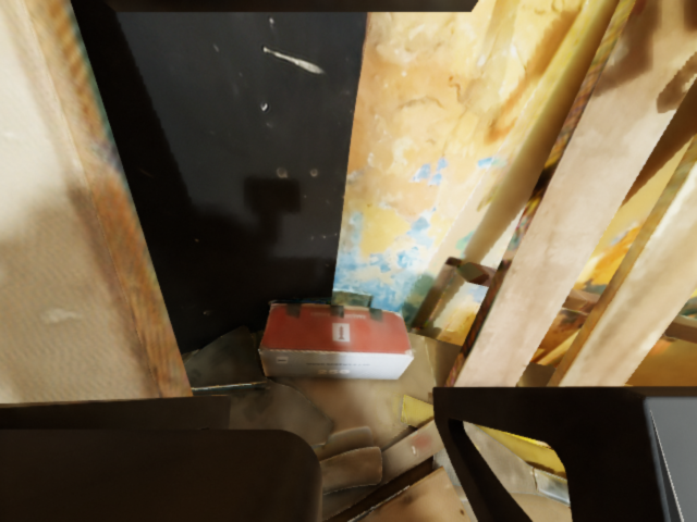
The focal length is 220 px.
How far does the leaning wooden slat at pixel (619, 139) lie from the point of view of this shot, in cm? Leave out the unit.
18.6
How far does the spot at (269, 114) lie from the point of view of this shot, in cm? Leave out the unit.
18.1
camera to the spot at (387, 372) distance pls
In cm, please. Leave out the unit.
29.3
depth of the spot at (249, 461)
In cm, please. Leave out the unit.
2.3
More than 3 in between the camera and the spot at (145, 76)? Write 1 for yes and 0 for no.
1
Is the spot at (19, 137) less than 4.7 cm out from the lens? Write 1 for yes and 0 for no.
0
